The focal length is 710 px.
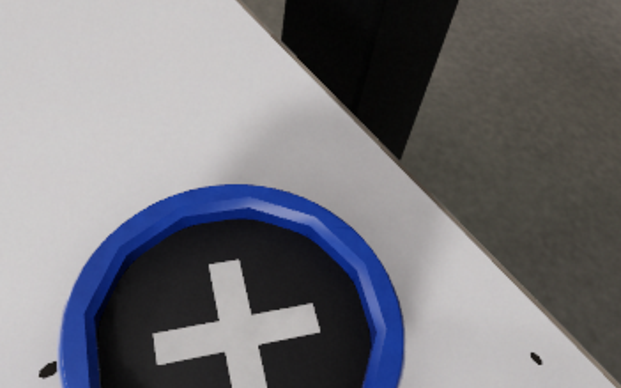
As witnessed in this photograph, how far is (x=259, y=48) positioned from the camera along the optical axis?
8.92 inches

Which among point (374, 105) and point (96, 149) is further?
point (374, 105)

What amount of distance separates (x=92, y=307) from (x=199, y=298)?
19mm

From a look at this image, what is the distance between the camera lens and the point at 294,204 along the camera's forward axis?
0.479ft

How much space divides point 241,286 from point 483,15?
136.6 cm

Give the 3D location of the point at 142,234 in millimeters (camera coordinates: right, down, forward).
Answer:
(-32, 8, 138)

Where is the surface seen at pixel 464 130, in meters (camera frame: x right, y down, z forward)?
(0.267, -0.111, 1.219)

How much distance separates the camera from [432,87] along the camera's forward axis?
126.7 cm

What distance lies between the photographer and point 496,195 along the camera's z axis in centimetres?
114.7

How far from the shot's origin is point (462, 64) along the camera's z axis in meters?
1.31

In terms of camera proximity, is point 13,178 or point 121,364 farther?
point 13,178

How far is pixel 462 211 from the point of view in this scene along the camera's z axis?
1120 mm

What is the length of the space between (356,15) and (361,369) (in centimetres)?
20.3

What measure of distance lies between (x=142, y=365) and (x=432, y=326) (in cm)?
7.8

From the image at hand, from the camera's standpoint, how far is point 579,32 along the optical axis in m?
1.41

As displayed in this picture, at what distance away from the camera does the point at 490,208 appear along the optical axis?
113.1 cm
